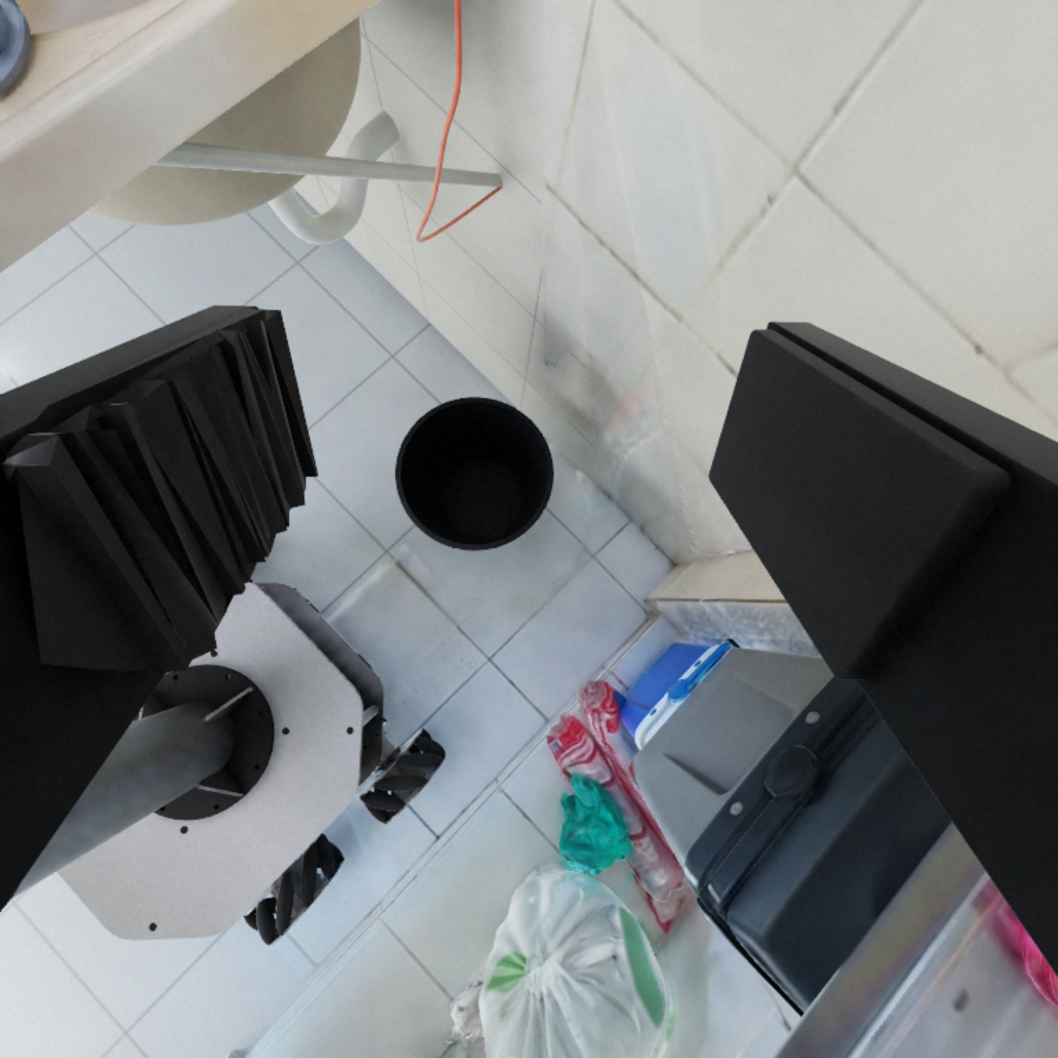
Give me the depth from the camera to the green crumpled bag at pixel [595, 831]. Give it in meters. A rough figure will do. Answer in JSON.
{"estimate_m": 0.96}
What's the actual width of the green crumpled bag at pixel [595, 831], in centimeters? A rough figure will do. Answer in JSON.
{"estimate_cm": 13}
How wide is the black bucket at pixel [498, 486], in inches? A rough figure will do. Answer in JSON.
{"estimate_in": 12}
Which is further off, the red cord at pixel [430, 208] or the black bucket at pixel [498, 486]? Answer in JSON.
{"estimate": "black bucket"}
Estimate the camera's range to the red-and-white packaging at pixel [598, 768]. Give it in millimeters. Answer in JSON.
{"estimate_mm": 1019}
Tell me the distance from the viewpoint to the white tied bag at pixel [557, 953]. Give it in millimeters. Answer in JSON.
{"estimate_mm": 851}
